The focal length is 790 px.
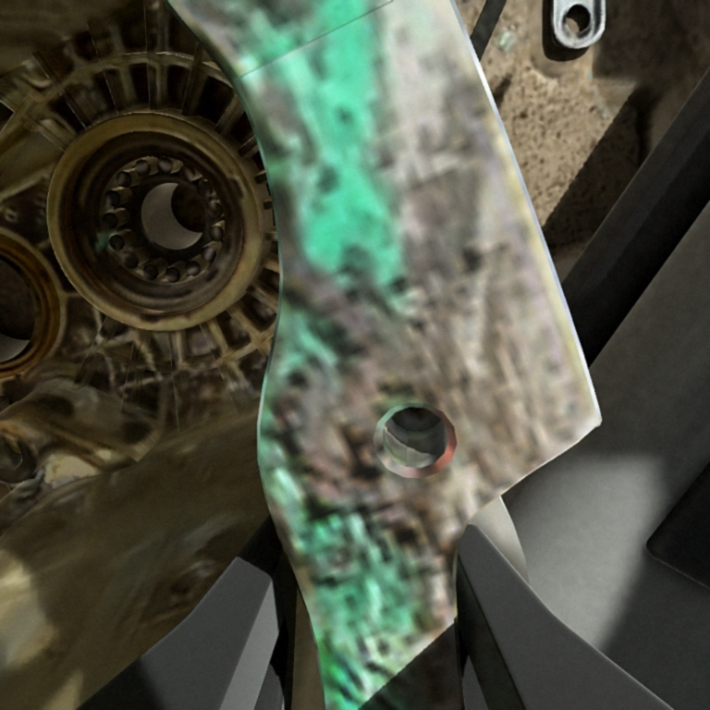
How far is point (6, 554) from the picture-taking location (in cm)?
34.5

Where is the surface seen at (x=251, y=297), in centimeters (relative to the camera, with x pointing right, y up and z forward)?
(-5.6, 3.1, 42.7)

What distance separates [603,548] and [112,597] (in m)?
0.20

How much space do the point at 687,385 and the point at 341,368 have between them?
0.27 m

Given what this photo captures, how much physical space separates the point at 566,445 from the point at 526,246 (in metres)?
0.02

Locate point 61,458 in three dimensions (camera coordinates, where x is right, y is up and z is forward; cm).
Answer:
(-15.1, -5.3, 40.7)

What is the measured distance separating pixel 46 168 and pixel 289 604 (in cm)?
36.7

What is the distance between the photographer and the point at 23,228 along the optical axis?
1.398ft

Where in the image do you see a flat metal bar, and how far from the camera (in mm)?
(556, 22), 445 mm

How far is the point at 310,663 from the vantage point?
180mm

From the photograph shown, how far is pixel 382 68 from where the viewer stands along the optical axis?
0.224ft

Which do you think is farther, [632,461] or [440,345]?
[632,461]

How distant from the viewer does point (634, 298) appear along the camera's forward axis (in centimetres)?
38.2

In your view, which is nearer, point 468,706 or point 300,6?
point 300,6

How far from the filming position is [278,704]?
3.91 inches

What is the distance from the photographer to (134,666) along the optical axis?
0.235ft

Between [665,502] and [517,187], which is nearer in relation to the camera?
[517,187]

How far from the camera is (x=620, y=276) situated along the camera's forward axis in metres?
0.38
